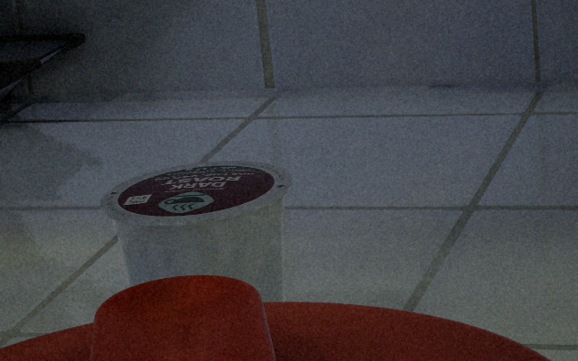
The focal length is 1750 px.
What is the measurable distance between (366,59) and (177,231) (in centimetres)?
29.2

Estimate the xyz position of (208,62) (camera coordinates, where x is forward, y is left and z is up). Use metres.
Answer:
(0.736, 0.034, 0.050)

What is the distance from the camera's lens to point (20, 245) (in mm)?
575

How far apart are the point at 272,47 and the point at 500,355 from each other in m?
0.463

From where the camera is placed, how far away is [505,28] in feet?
2.282

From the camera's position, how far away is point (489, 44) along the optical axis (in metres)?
0.700

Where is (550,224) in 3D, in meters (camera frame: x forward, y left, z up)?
(0.544, -0.081, -0.014)

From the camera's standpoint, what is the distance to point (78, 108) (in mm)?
744

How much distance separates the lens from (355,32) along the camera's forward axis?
714mm

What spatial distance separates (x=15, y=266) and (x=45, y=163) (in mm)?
117

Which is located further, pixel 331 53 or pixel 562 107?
pixel 331 53

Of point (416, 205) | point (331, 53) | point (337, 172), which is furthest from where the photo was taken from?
point (331, 53)

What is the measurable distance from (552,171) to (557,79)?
108 millimetres

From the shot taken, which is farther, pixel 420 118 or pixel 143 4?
pixel 143 4

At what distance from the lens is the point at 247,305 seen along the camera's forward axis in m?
0.271

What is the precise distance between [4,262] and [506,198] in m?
0.164

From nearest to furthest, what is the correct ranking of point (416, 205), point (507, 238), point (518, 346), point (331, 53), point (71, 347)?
point (518, 346) < point (71, 347) < point (507, 238) < point (416, 205) < point (331, 53)

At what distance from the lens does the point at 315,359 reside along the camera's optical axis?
28.1 centimetres

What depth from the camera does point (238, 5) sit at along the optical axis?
725 mm

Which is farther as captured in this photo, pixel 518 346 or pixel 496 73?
pixel 496 73

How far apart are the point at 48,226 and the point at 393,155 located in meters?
0.128

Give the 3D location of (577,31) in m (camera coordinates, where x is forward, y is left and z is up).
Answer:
(0.687, -0.113, 0.059)

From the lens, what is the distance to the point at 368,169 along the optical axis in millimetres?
619
